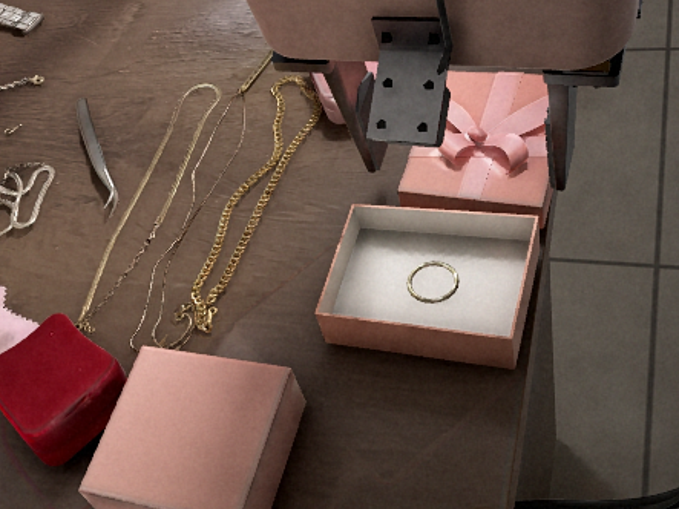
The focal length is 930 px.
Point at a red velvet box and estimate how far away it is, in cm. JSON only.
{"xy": [82, 391], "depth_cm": 42.0}
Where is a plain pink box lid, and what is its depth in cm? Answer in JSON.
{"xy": [190, 428], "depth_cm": 39.1}
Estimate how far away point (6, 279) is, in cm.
52.5
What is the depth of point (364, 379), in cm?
41.9
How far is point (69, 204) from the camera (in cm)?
55.0
